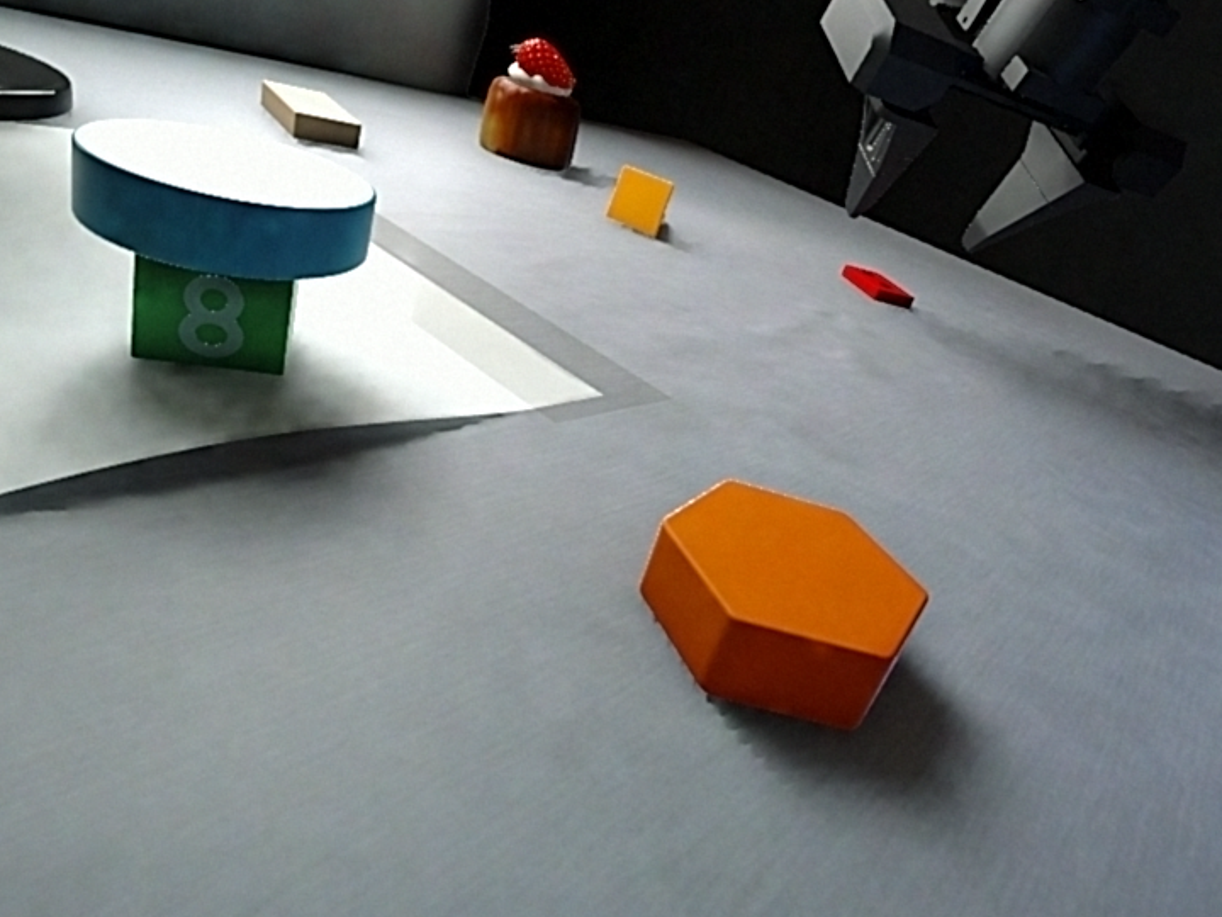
What distance is the orange hexagonal block at (793, 600) from the camera at?

132mm

How broad is the orange hexagonal block at (793, 600)?

46mm

Distance from camera: which is greater, the blue round block at (185, 206) or the beige block at (291, 111)?

the beige block

